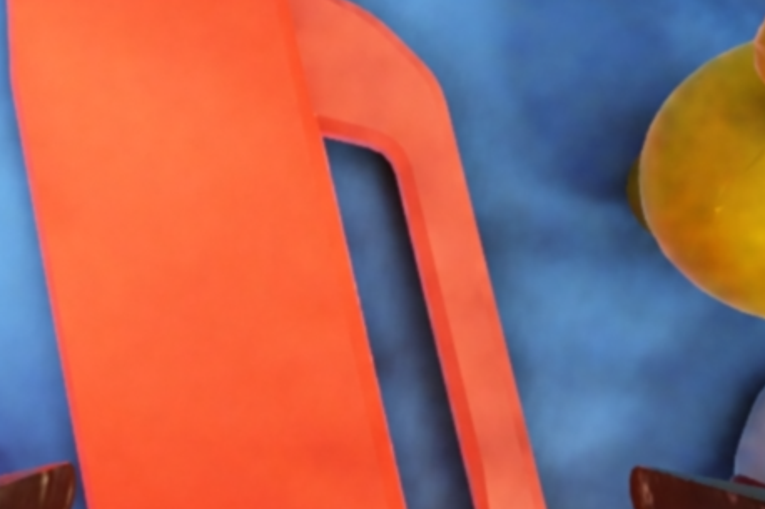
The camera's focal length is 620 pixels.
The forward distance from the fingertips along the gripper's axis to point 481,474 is 4.7 cm.
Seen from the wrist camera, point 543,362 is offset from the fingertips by 5.5 cm to the right.
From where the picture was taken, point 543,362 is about 16.8 cm away.
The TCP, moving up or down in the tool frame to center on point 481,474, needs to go 1.6 cm down.
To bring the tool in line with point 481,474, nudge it right.
